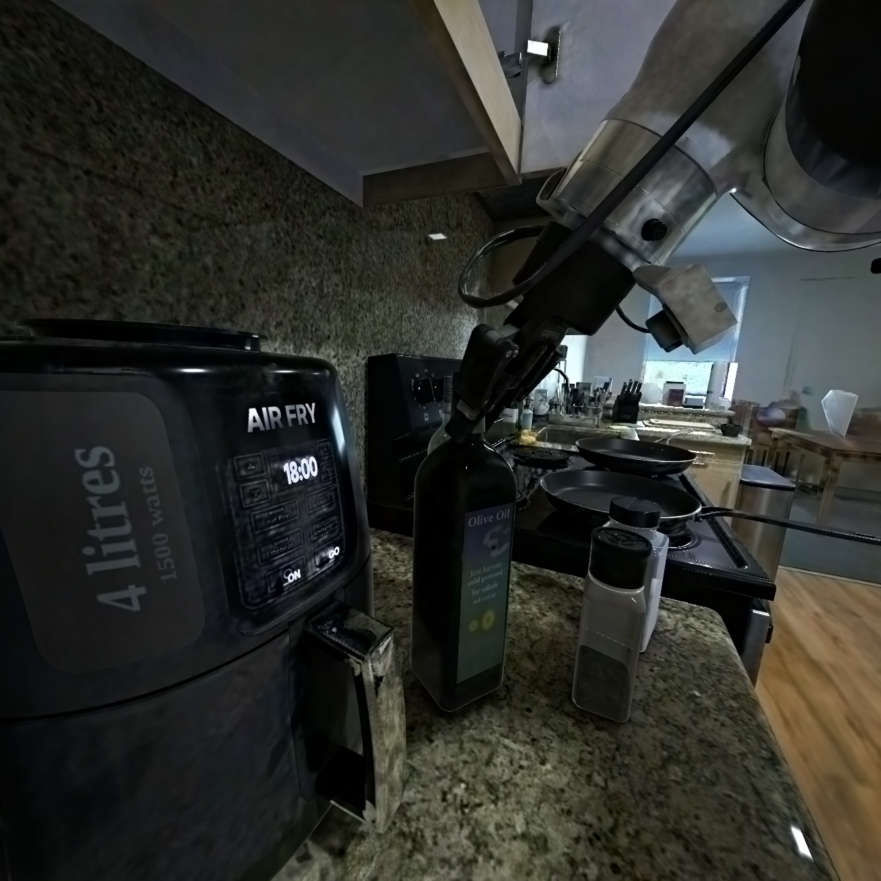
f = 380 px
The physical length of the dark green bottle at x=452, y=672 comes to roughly 24.5cm.
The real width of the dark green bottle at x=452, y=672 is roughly 9.2cm.
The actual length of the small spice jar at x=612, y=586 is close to 17.7cm.
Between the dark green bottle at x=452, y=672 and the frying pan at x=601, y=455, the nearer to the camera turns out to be the dark green bottle.
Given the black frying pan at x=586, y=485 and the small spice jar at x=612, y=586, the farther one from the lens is the black frying pan.
